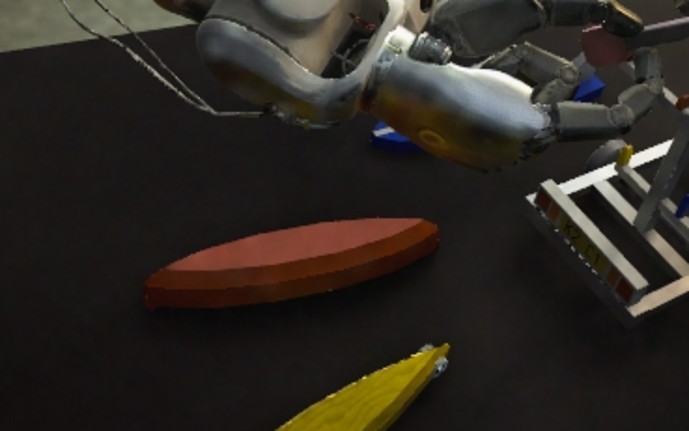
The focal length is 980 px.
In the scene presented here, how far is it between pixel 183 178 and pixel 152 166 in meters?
0.029

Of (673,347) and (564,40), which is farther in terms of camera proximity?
(564,40)

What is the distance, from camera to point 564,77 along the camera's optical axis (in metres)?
0.593

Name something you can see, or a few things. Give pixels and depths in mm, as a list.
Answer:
- red canoe (238, 262): 705 mm
- trailer (656, 206): 745 mm

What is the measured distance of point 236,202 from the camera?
0.794 metres

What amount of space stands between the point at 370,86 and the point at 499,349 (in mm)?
250

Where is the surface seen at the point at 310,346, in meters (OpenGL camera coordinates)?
(-0.024, -0.095, -0.708)

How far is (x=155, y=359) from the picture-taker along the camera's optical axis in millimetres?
687

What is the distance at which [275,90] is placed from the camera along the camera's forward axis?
0.573 meters

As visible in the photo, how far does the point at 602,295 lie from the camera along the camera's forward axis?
0.735 metres

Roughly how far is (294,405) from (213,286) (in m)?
0.102

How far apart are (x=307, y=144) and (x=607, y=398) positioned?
12.93 inches

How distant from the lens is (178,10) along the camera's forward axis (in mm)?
630

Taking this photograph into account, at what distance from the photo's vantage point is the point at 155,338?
69.9 centimetres

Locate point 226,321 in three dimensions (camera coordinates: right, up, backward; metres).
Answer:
(-0.086, -0.078, -0.715)

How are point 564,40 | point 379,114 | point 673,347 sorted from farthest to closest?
point 564,40 > point 673,347 > point 379,114

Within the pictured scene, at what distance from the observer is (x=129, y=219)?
770 millimetres

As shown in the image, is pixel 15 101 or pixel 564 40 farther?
pixel 564 40
